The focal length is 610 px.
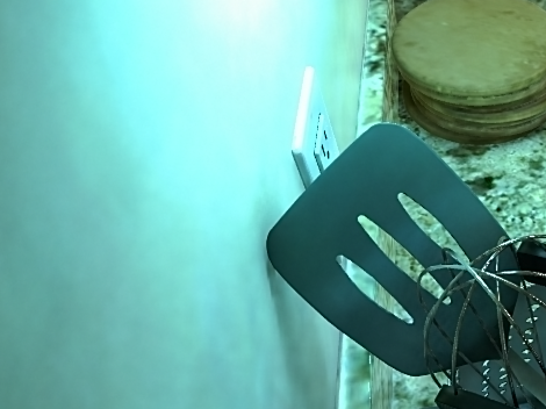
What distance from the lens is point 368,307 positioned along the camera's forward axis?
258 millimetres

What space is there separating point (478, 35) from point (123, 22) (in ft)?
1.661

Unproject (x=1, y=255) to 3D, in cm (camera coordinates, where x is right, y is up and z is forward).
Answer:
(-5.3, -0.9, 11.0)

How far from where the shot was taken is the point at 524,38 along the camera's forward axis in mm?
560

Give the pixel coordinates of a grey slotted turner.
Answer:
(340, 194)

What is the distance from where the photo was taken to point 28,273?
0.117 m

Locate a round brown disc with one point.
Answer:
[475, 130]

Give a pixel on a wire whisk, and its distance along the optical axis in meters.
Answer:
[498, 250], 0.196 meters

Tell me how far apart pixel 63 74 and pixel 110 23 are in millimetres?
27

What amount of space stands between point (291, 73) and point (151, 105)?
16.0 centimetres

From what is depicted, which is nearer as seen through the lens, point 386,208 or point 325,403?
point 386,208

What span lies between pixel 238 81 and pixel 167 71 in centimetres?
6.3

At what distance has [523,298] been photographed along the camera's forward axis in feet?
1.006

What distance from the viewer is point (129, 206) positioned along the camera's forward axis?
158 millimetres

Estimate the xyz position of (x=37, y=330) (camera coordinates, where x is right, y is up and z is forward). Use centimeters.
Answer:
(-4.9, -2.5, 11.8)

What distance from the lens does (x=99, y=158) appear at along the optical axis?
14.5 cm

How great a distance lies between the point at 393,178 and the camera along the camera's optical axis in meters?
0.252

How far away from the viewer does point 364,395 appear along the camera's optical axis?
0.365m
